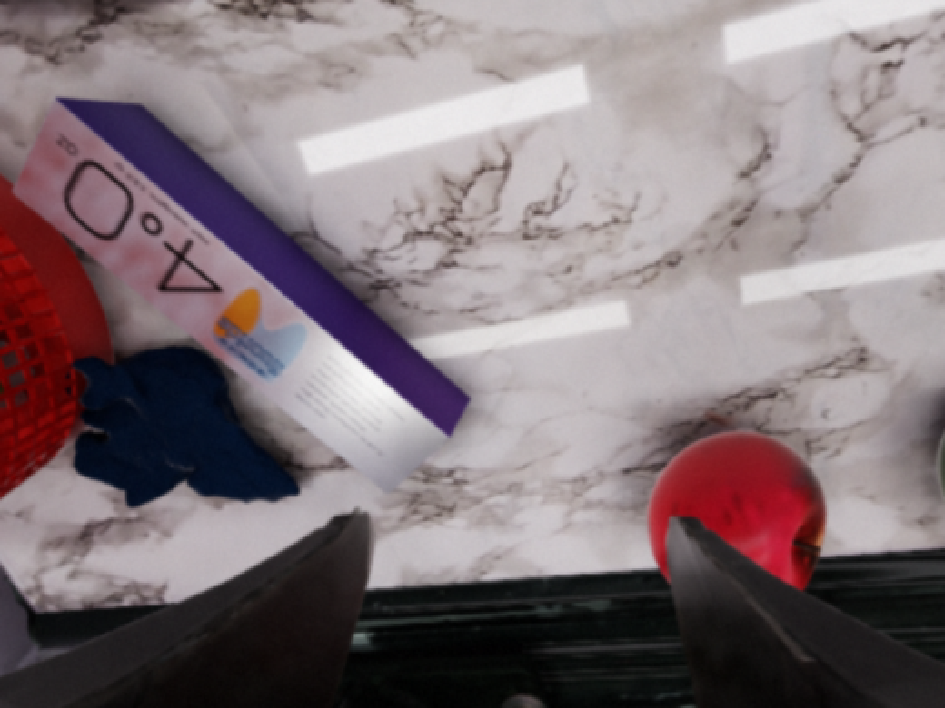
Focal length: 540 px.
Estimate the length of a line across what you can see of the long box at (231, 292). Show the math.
Actual size ≈ 6.0 cm
Opposite edges: (194, 339), (281, 230)
Apparent size = √((281 − 194)² + (339 − 230)²) = 139 px
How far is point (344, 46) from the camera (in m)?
0.212
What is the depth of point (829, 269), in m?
0.228
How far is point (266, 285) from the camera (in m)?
0.214
